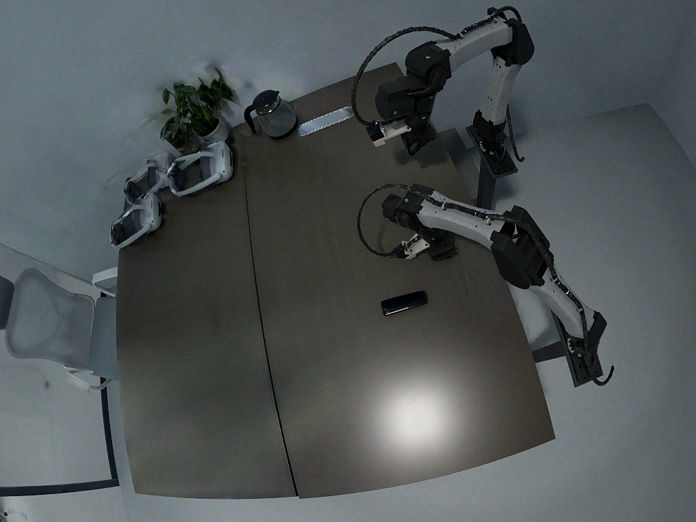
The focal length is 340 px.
Camera distance of the glass kettle located at column 265, row 105?
around 106.7 cm
Is the camera closer to the surface at column 601, row 235 than to the potted green plant located at column 213, row 127? Answer yes or no.
no
How far is it from the white vr headset located at column 213, row 160 over to the potted green plant located at column 213, row 127?
around 17.0 cm
Work out how far the white vr headset located at column 213, row 160 is from the camera's viewpoint.
around 116.2 cm
